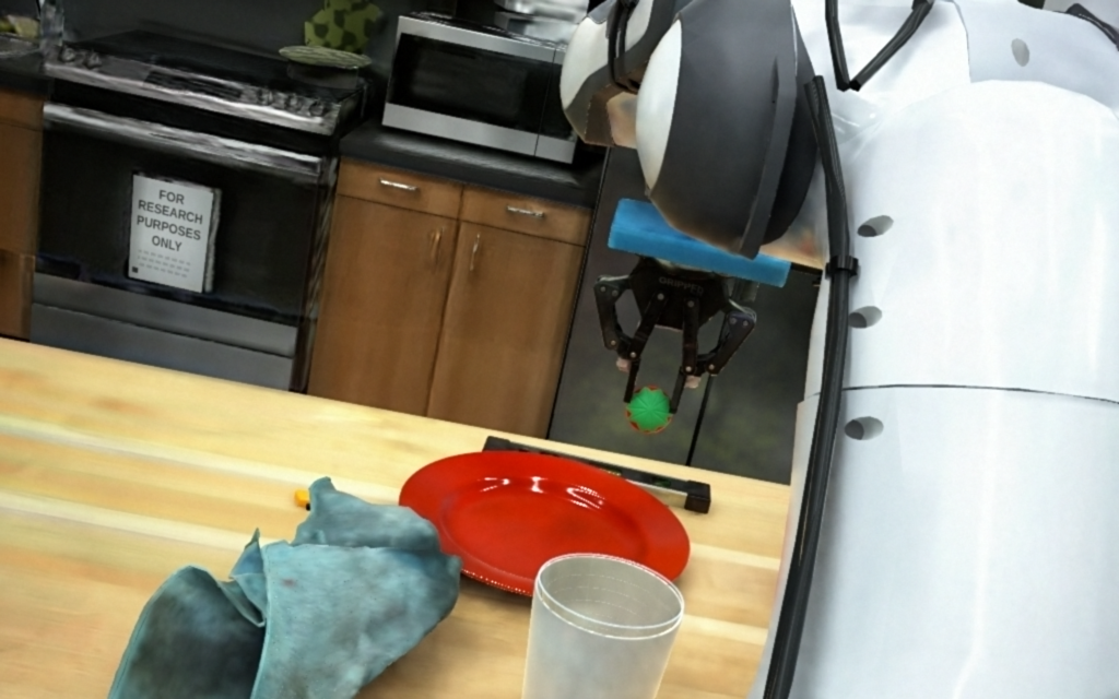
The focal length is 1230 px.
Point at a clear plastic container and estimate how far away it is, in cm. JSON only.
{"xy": [639, 603], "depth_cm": 83.5}
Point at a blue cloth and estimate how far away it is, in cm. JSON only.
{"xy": [325, 638], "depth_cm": 80.9}
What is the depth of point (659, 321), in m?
1.01
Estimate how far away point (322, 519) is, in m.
0.91
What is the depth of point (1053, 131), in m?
0.35
